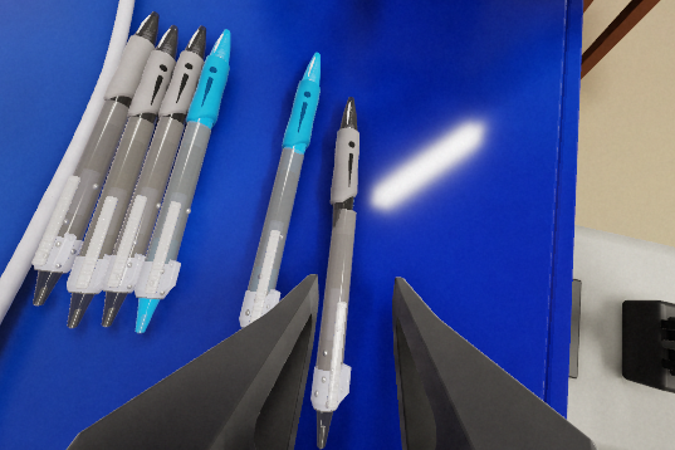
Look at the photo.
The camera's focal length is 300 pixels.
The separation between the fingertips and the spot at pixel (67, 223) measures 0.119 m.
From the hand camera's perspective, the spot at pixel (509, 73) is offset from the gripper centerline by 0.069 m up.
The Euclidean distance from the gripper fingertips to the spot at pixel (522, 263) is 0.078 m.
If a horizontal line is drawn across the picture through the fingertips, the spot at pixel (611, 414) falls below it.
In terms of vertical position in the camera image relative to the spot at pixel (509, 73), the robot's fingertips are further down.
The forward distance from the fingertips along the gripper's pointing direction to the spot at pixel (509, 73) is 0.092 m.
